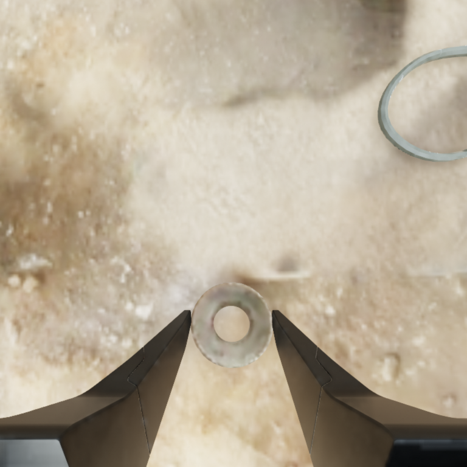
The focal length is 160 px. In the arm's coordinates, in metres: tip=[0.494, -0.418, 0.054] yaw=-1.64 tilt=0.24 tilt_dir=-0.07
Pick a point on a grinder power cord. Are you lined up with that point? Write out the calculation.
Grinder power cord: pixel (388, 131)
Going straight down, the gripper lands at: (229, 307)
Offset right in the image ≈ 0.119 m
Offset up in the image ≈ 0.134 m
Image right, in the arm's axes = (cos(yaw), sin(yaw)) = (cos(-1.64), sin(-1.64)) = (-0.069, -0.998)
Image up, in the arm's axes = (-sin(yaw), cos(yaw)) = (0.998, -0.069)
Move = offset right * image right + offset up * image up = 0.119 * (-0.069, -0.998) + 0.134 * (0.998, -0.069) = (0.126, -0.128) m
New position = tip + move = (0.494, -0.418) + (0.126, -0.128) = (0.620, -0.546) m
Distance to move = sqrt(0.126^2 + (-0.128)^2) = 0.180 m
Lined up (within 0.02 m)? 0.180 >= 0.02, so no
